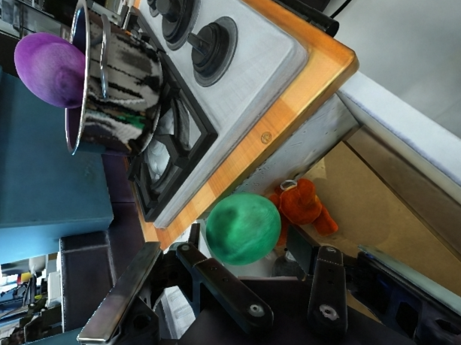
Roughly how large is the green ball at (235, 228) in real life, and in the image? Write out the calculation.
Actual size: about 6.0 cm
Opposite edges: (206, 228), (281, 228)
Size in the image = 281 - 206 = 75 px
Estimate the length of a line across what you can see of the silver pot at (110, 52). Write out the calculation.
Actual size: about 6.3 cm
Opposite edges: (84, 76), (162, 81)
Size in the image = sqrt((162 - 84)^2 + (81 - 76)^2) = 78 px
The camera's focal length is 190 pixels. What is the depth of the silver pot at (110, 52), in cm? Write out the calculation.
Distance from the camera = focal length * actual size / size in the image = 190 * 6.3 / 78 = 15.3 cm
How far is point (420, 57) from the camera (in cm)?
46.9
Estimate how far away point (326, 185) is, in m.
0.185
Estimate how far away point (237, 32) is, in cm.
13.9
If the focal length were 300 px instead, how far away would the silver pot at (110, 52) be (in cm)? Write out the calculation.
Distance from the camera = focal length * actual size / size in the image = 300 * 6.3 / 78 = 24.2 cm
